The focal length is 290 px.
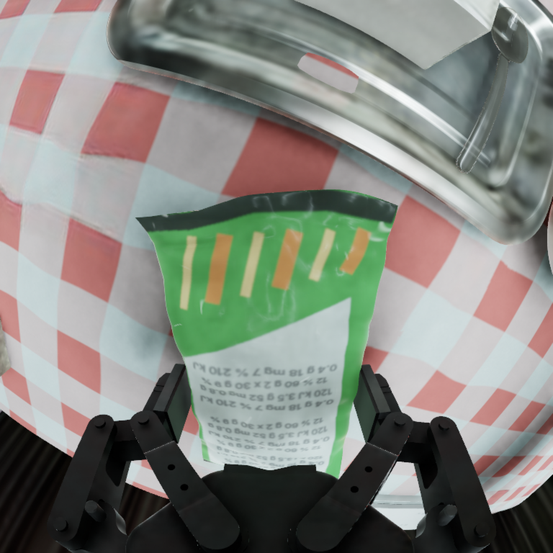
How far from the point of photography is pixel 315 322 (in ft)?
0.35

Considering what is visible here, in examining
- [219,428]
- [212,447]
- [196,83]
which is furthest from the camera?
[212,447]

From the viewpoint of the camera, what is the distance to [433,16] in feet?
0.21

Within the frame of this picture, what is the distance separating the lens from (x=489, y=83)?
10.1 cm

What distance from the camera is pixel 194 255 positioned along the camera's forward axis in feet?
0.33

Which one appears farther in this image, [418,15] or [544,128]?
[544,128]

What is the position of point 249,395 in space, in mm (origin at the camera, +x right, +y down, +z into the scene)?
(-11, 49, 112)

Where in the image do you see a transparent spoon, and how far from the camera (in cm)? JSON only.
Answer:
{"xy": [476, 145], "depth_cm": 10.8}

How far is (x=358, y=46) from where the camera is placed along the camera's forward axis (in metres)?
0.10

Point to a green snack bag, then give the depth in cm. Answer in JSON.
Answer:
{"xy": [245, 340], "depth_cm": 10.3}

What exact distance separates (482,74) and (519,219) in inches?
3.23

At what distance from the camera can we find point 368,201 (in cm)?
9.1

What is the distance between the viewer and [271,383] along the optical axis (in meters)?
0.11

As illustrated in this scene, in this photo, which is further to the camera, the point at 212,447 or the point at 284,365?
the point at 212,447

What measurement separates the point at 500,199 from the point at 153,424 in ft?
0.65

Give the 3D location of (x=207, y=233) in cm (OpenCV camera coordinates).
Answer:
(-2.5, -1.5, 10.0)

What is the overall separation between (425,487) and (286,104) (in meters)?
0.16

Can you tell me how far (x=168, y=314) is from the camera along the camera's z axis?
112mm

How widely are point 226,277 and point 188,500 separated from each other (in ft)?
0.25
